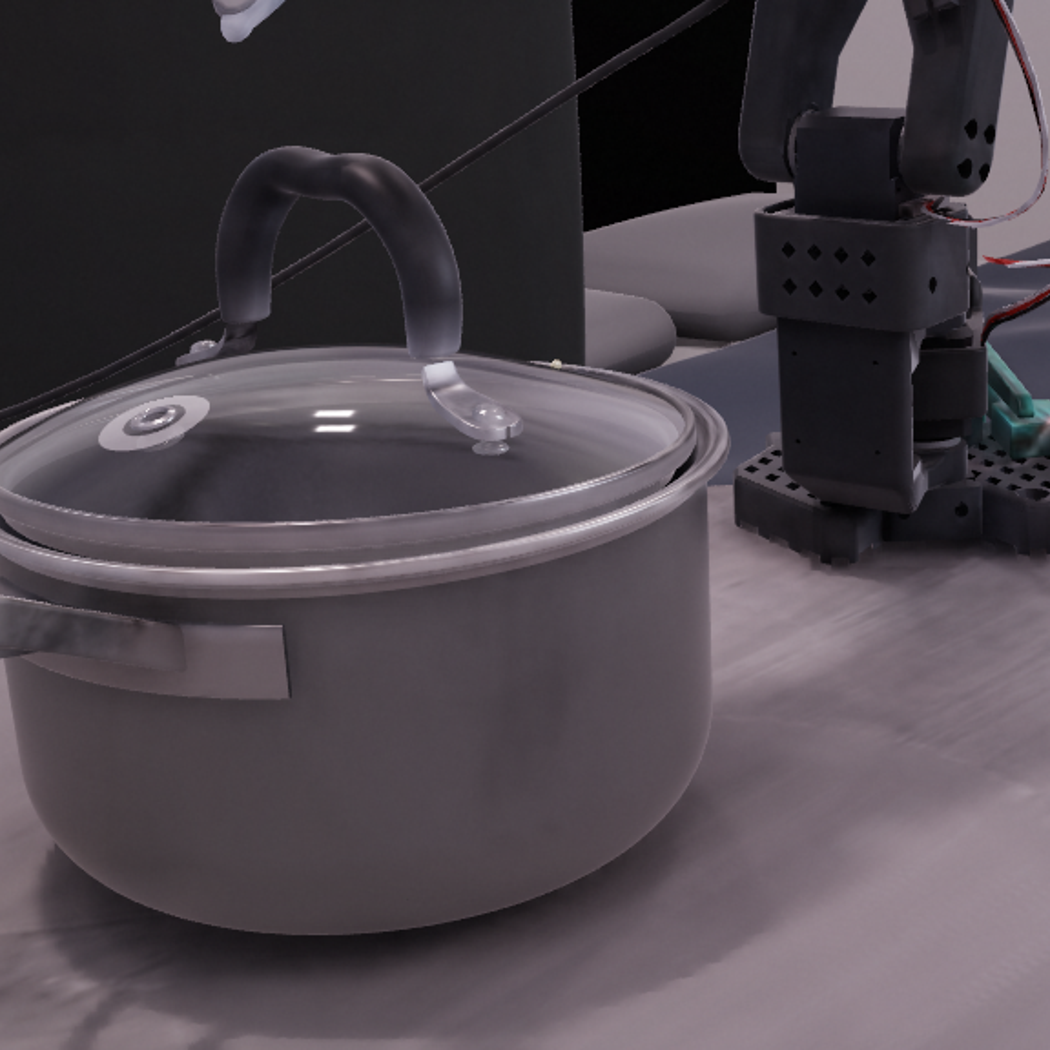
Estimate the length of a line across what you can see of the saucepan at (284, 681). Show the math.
Physical size ~ 13.7 cm
Edge pixels: (14, 725), (710, 613)
Size in pixels = sqrt((710 - 14)**2 + (725 - 613)**2) = 705 px
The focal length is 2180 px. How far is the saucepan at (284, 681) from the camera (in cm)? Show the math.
Depth = focal length * physical size / size in pixels = 2180 * 13.7 / 705 = 42.4 cm
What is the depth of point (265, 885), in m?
0.399
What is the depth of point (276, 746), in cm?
38.9
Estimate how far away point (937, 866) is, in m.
0.437
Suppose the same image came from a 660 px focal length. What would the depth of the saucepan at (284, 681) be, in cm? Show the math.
Depth = focal length * physical size / size in pixels = 660 * 13.7 / 705 = 12.8 cm
